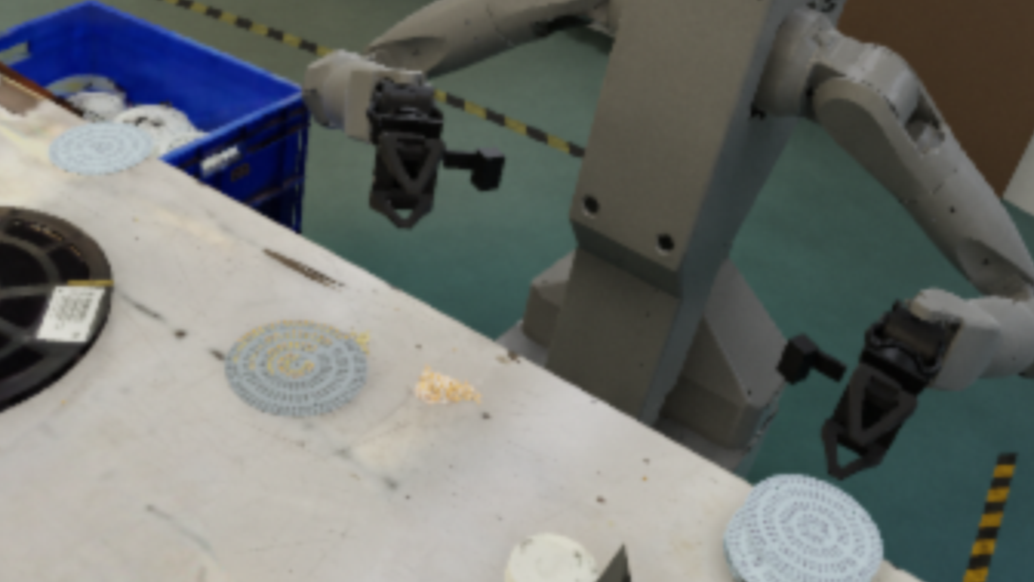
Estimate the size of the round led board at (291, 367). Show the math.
Physical span ≈ 12.9 cm
Edges: (224, 367), (369, 367)
Span in pixels = 369 - 224 = 145 px
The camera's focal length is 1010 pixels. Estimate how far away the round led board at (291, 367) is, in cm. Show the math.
Distance from the camera = focal length × physical span / span in pixels = 1010 × 12.9 / 145 = 89.9 cm
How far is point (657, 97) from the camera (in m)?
1.232
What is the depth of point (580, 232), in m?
1.430
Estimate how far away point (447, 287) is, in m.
2.342
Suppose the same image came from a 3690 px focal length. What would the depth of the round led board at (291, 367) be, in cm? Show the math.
Distance from the camera = focal length × physical span / span in pixels = 3690 × 12.9 / 145 = 328.3 cm
